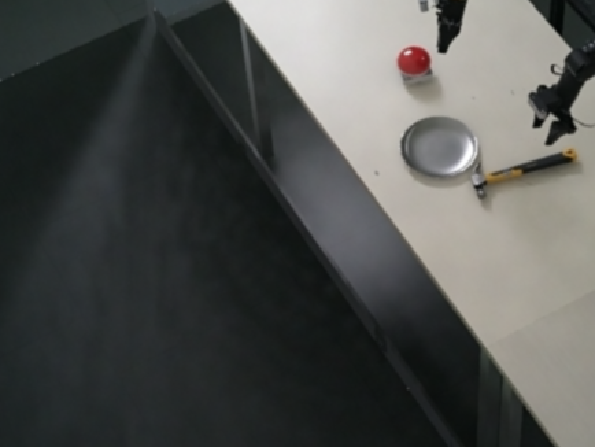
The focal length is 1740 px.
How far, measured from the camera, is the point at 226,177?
17.781 feet

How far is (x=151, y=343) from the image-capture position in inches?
200.18

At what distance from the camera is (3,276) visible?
5.258 m

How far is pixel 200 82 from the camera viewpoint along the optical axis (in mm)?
5585

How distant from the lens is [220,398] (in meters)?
4.962

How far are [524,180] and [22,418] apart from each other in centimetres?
161.5

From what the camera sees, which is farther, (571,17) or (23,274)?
(571,17)

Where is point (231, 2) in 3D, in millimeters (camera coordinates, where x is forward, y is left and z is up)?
(4830, 184, 614)

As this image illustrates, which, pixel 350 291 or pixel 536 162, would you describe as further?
pixel 350 291

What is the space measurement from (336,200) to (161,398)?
848 millimetres

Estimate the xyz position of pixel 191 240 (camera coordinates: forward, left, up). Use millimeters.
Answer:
(5289, 323, -52)

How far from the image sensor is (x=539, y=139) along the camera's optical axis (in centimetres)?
448.3

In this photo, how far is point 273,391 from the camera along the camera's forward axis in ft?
16.286

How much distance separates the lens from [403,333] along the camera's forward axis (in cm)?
504.7

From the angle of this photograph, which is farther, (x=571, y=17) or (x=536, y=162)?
(x=571, y=17)

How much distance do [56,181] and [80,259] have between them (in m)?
0.314

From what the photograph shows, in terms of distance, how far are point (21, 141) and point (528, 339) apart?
2086 millimetres
